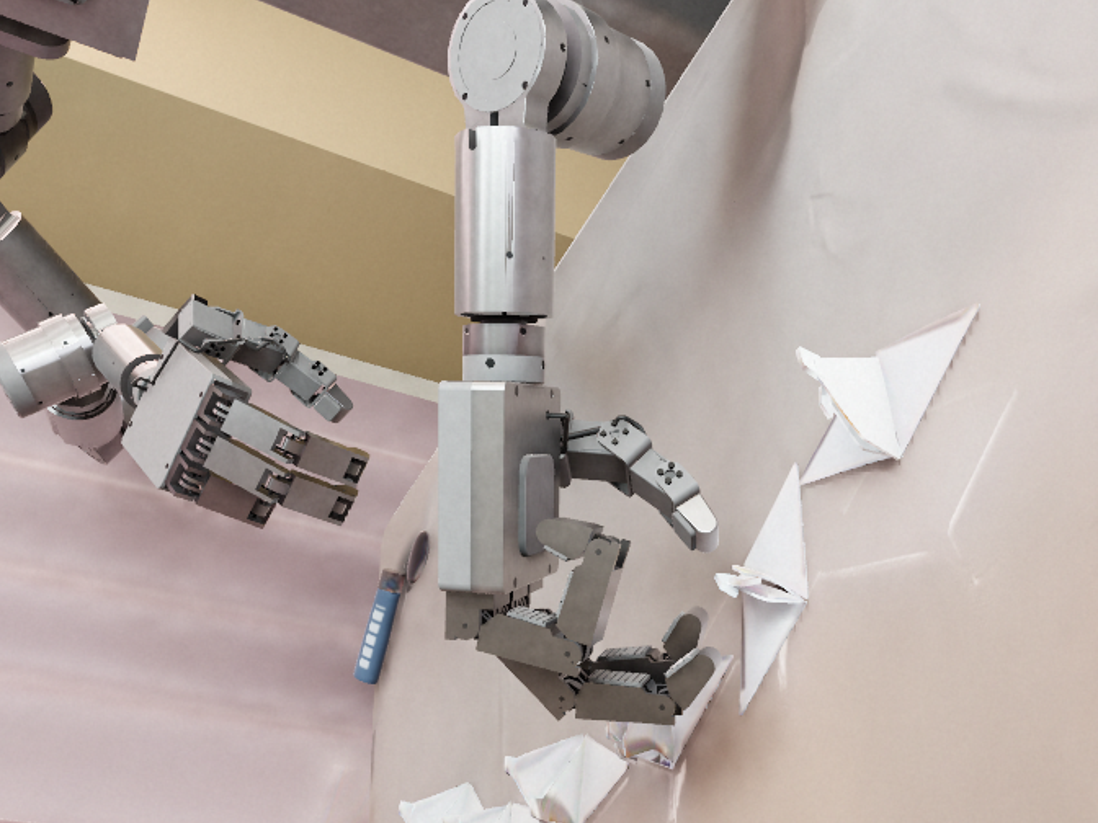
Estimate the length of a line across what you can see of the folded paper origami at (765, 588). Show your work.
True size ≈ 4.5 cm
Edges: (725, 592), (806, 585)
Size in the image = √((806 - 725)² + (592 - 585)²) = 81 px
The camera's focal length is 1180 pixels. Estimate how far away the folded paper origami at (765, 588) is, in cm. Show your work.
Depth = focal length · true size / size in the image = 1180 · 4.5 / 81 = 65.6 cm
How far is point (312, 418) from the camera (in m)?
1.602
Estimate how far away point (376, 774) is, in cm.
123.2
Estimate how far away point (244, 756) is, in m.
1.266
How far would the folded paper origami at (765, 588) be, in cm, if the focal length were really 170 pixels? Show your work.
Depth = focal length · true size / size in the image = 170 · 4.5 / 81 = 9.4 cm
